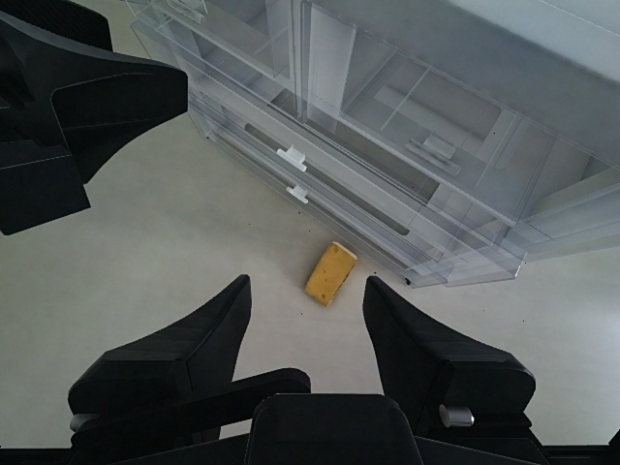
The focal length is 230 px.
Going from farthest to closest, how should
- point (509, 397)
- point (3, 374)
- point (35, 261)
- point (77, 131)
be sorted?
point (35, 261)
point (3, 374)
point (77, 131)
point (509, 397)

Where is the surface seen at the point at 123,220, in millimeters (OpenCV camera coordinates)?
(-230, -15, 289)

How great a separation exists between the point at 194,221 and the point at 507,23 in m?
0.30

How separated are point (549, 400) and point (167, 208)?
0.48 metres

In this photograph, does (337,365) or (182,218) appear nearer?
(337,365)

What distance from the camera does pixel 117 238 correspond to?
28.1 cm

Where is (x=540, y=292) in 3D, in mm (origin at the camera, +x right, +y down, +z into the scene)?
(278, 72, 282)

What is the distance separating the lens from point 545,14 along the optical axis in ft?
0.24

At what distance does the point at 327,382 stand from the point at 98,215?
33.5 centimetres

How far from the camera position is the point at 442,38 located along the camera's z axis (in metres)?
0.08

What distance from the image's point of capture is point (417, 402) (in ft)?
0.22

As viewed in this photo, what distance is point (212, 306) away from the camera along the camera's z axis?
0.291ft

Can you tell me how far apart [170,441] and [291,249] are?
0.23m

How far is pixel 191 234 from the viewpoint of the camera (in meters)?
0.29

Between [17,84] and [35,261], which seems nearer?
[17,84]

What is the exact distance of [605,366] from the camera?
25.9cm

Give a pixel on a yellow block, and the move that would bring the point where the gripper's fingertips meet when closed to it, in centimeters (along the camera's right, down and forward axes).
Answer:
(333, 263), offset (2.6, 0.2, 12.0)

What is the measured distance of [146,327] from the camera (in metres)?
0.25
